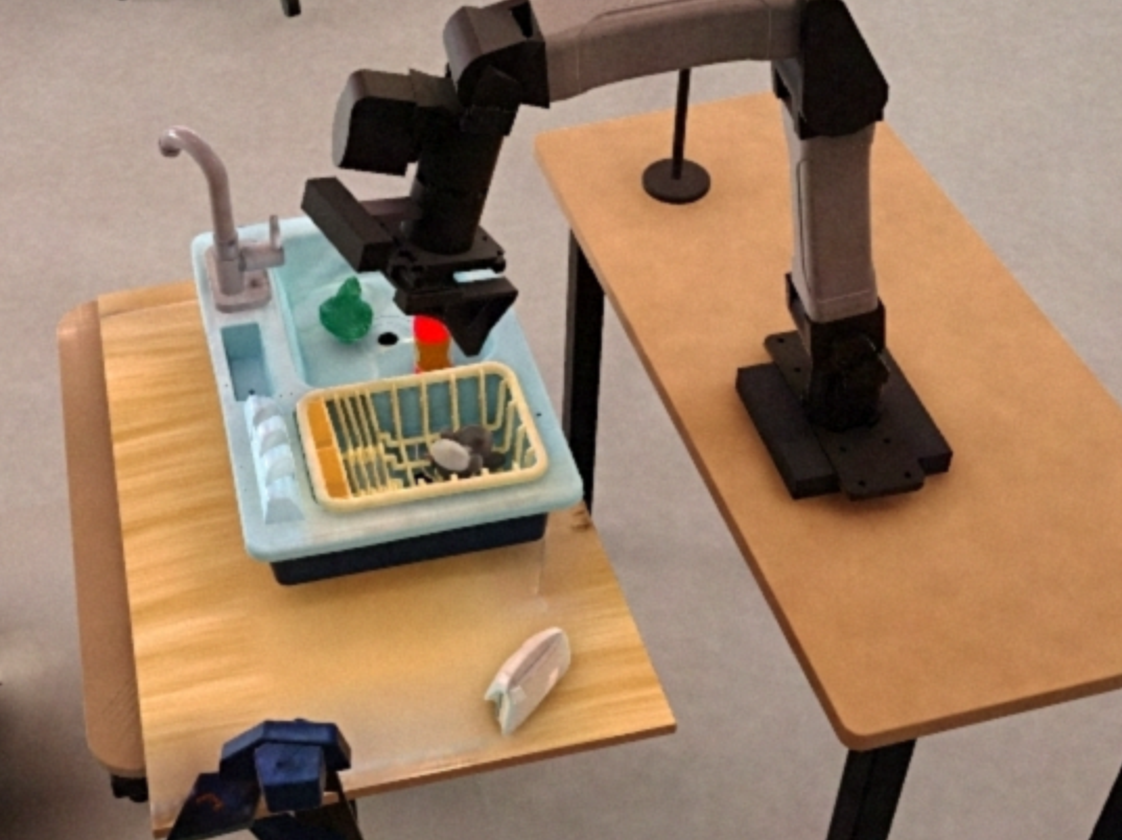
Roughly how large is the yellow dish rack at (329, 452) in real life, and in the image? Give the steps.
True span: about 18.5 cm
Edge pixels: (305, 455), (530, 417)
Span in the image = sqrt((530 - 305)^2 + (455 - 417)^2) = 228 px
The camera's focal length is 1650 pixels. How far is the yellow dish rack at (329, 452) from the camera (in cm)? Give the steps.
Depth = focal length * true span / span in the image = 1650 * 18.5 / 228 = 133.9 cm
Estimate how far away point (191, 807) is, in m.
1.176
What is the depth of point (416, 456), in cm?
138.2
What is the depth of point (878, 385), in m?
1.399
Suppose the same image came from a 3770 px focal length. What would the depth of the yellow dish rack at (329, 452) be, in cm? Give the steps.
Depth = focal length * true span / span in the image = 3770 * 18.5 / 228 = 305.9 cm
